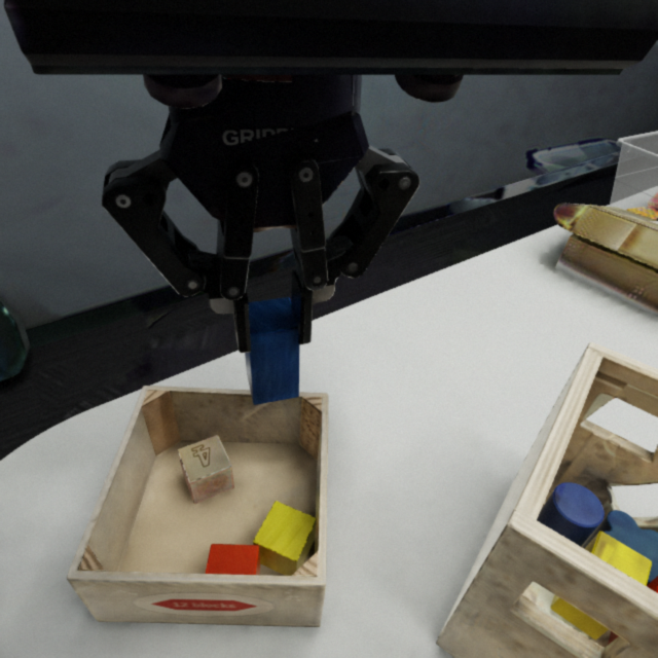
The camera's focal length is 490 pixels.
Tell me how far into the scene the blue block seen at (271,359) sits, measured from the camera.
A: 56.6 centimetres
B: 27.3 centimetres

B

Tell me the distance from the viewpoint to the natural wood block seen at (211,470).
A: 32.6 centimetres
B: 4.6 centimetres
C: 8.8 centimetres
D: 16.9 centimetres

A

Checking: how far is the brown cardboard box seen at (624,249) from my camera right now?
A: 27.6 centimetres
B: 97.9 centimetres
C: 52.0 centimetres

C

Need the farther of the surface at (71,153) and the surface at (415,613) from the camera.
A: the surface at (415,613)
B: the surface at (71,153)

B

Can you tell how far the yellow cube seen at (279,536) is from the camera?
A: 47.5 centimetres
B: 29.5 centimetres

B

